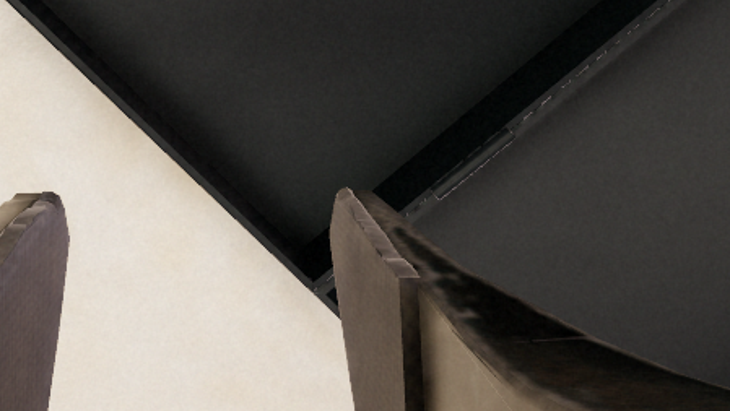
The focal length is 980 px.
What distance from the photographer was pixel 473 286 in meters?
0.107

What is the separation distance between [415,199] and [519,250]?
0.049 m

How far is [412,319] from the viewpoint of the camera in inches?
4.30

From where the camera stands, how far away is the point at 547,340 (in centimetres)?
9.3

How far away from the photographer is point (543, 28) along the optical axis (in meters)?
0.252

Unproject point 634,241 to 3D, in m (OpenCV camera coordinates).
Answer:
(0.075, 0.009, 0.292)

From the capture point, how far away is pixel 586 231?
28.6 centimetres

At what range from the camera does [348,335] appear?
0.469 feet

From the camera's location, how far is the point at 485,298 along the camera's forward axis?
103 mm

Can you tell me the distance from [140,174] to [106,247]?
0.90 inches

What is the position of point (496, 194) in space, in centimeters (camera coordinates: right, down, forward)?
(3.5, -0.4, 27.2)

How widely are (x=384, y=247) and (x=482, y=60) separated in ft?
0.462

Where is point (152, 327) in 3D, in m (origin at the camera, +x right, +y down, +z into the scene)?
(-0.059, 0.034, 0.267)

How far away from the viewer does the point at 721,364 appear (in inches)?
12.76

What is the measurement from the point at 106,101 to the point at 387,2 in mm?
73

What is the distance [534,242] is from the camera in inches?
11.14
